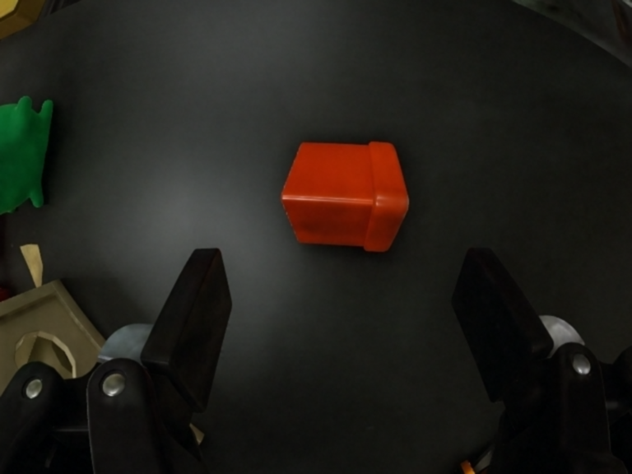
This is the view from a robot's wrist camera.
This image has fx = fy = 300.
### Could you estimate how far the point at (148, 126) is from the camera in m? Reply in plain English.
From the viewpoint of this photo, the point at (148, 126) is 0.130 meters away.

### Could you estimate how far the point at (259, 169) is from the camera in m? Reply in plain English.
From the viewpoint of this photo, the point at (259, 169) is 0.132 meters away.

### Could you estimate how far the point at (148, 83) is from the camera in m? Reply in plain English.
From the viewpoint of this photo, the point at (148, 83) is 0.127 meters away.

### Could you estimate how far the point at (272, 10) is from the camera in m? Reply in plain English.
From the viewpoint of this photo, the point at (272, 10) is 0.120 meters away.

